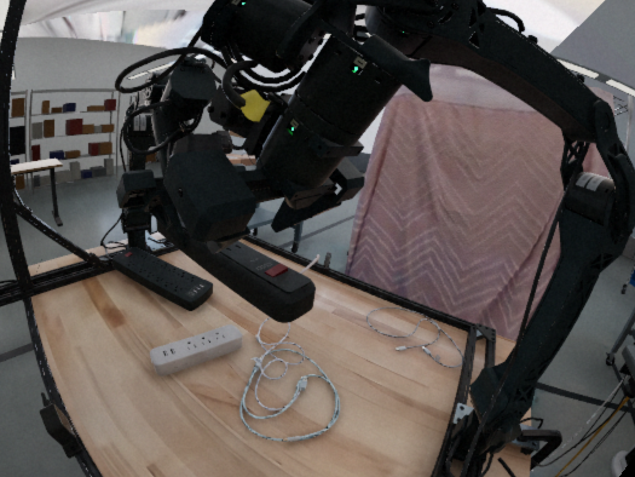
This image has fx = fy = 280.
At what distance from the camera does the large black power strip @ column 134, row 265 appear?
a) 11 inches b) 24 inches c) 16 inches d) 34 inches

b

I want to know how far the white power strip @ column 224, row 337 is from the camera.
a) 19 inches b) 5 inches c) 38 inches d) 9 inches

a

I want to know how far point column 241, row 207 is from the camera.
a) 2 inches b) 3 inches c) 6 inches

c

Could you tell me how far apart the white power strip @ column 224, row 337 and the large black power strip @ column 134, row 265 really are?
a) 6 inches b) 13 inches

b

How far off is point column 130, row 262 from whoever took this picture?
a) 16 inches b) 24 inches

b

